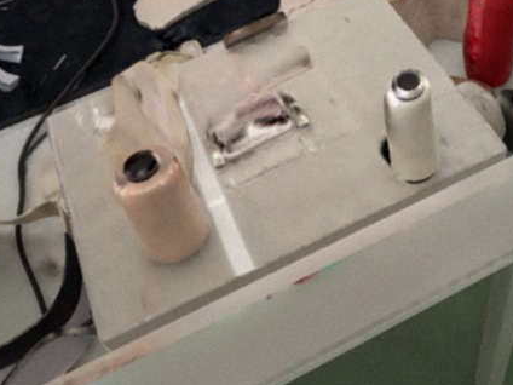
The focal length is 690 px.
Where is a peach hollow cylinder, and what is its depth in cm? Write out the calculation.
Position in the image: (142, 176)
Endpoints: (129, 219), (192, 187)
Span in pixels = √((192 - 129)² + (219 - 187)²) = 71 px
Real span ≈ 5.6 cm
Distance = focal length · real span / span in pixels = 690 · 5.6 / 71 = 54.4 cm
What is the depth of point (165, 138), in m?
0.65
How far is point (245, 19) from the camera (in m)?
0.95
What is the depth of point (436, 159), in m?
0.62
